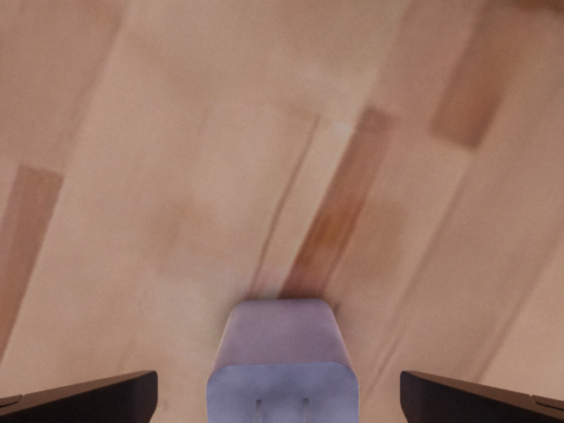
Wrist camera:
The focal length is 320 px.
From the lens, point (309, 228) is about 126mm away.
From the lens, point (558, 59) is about 118mm away.
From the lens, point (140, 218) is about 124mm away.
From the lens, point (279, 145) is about 121mm away.
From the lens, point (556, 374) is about 134mm away.
